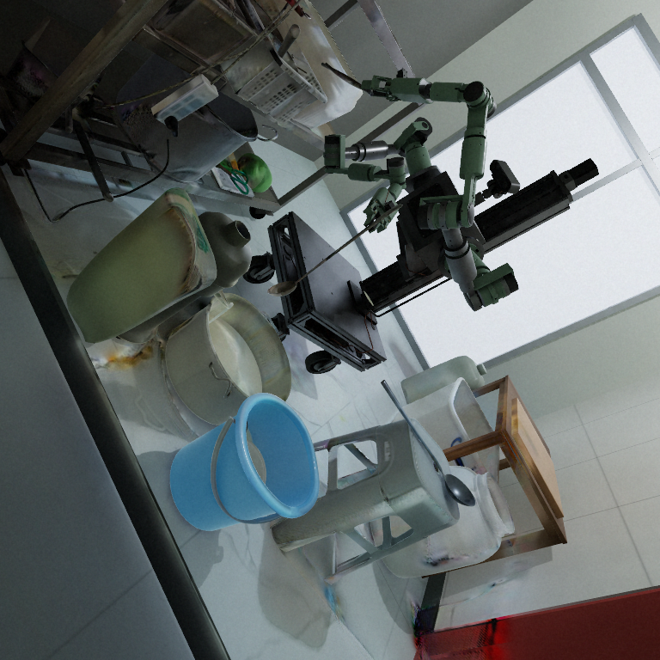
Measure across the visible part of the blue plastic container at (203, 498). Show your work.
True span ~ 40.8 cm
Opposite edges: (170, 473), (314, 449)
Span in pixels = sqrt((314 - 170)**2 + (473 - 449)**2) = 146 px
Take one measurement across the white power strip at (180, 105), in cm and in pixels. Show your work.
True span ~ 17.8 cm
Opposite edges: (163, 123), (207, 79)
Span in pixels = sqrt((207 - 163)**2 + (123 - 79)**2) = 62 px
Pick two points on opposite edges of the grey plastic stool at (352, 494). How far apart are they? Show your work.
True span ~ 42.1 cm
Opposite edges: (326, 440), (383, 557)
Span in pixels = sqrt((383 - 326)**2 + (557 - 440)**2) = 130 px
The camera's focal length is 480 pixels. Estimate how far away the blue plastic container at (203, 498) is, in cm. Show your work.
Distance = focal length * true span / span in pixels = 480 * 40.8 / 146 = 134.1 cm
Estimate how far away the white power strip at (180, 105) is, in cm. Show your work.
Distance = focal length * true span / span in pixels = 480 * 17.8 / 62 = 137.8 cm
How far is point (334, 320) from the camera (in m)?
1.834
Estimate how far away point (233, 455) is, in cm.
118.0
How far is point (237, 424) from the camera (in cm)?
117.5
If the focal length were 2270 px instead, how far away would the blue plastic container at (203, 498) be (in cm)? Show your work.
Distance = focal length * true span / span in pixels = 2270 * 40.8 / 146 = 634.4 cm
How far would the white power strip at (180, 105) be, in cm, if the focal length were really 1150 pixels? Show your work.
Distance = focal length * true span / span in pixels = 1150 * 17.8 / 62 = 330.2 cm
